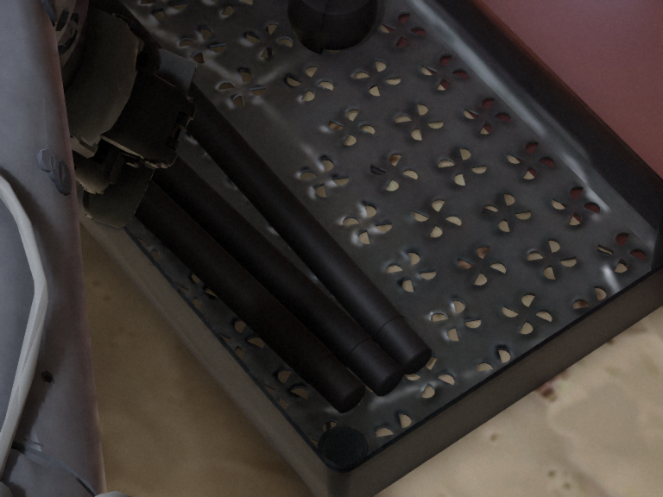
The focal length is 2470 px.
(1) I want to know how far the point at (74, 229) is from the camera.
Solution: 498 mm.
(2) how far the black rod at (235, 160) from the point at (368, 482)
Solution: 139 mm.
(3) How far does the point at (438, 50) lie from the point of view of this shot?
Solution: 945 mm.
